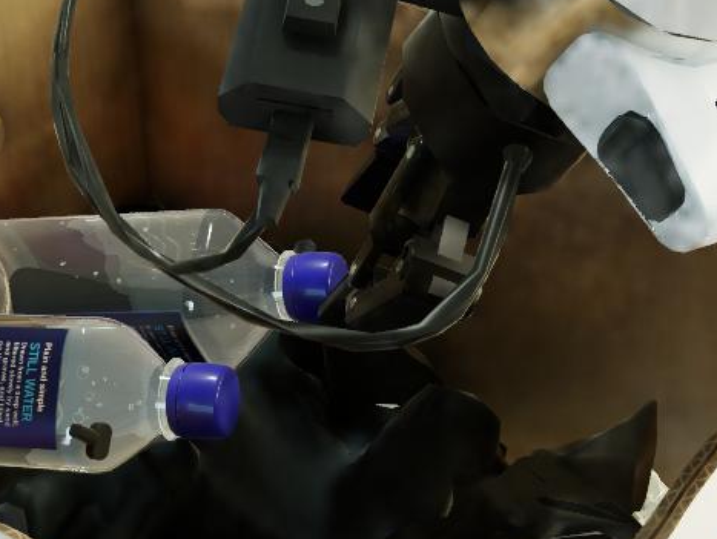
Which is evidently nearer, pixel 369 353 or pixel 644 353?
pixel 644 353

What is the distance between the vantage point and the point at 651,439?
1.787ft

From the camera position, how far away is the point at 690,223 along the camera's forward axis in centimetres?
39.4

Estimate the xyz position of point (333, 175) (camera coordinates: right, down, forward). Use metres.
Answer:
(-0.012, -0.046, 0.679)

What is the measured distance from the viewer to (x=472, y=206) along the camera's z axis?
475 mm

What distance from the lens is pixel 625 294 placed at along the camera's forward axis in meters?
0.601

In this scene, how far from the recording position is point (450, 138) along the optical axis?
17.89 inches

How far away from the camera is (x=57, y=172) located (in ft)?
2.290

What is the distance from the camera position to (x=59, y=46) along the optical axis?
514mm

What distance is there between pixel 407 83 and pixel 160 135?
297 millimetres

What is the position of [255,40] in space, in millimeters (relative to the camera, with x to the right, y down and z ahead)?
(-29, -64, 389)

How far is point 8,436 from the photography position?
54.5cm

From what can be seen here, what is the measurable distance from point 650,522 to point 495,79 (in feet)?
0.477

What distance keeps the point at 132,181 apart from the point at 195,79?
8.0 cm

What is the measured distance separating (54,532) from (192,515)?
0.064 metres

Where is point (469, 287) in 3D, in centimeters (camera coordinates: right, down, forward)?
(3.1, 0.5, 39.5)

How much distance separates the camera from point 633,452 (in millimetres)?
529

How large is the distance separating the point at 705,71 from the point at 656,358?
232 mm

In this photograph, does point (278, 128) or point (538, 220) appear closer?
point (278, 128)

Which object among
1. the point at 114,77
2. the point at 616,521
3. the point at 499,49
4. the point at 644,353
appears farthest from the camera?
the point at 114,77

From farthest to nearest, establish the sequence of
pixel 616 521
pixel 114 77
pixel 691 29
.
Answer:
pixel 114 77
pixel 616 521
pixel 691 29

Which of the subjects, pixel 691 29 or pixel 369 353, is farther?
pixel 369 353

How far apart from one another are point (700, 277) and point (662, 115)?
200 millimetres
